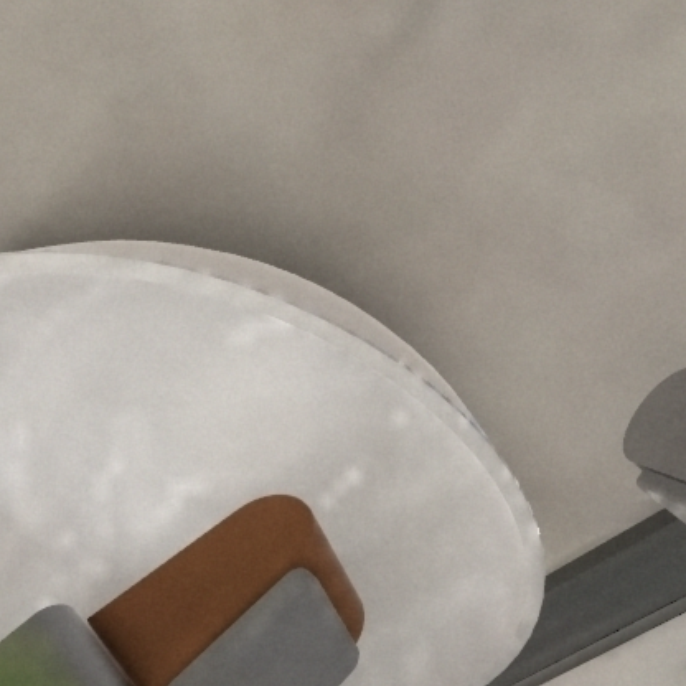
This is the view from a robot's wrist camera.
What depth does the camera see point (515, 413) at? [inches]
approximately 6.4in
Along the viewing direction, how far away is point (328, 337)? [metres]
approximately 0.098m
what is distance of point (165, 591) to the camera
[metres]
approximately 0.117m
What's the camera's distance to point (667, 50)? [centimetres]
approximately 10.7cm
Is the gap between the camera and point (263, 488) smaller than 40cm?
yes
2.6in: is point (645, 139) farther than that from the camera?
yes
